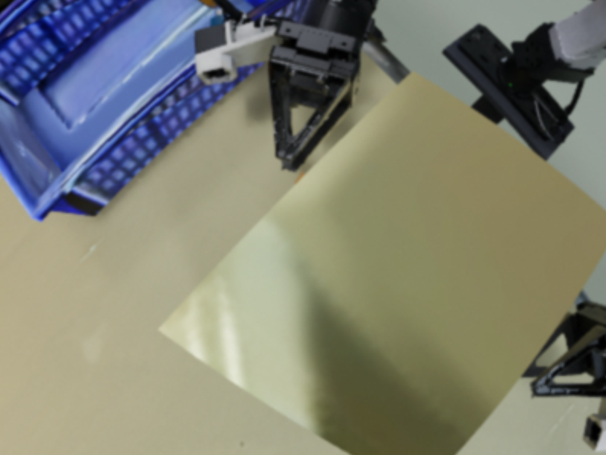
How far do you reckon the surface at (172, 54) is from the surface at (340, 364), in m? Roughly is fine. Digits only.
0.49

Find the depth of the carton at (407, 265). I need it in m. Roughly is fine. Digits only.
0.30

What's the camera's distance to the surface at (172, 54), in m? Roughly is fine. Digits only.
0.57

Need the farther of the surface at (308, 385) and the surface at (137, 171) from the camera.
surface at (137, 171)

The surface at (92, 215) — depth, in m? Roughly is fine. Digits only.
0.51

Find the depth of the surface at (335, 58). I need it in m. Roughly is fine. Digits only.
0.32

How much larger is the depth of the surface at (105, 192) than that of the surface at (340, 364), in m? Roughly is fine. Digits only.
0.21

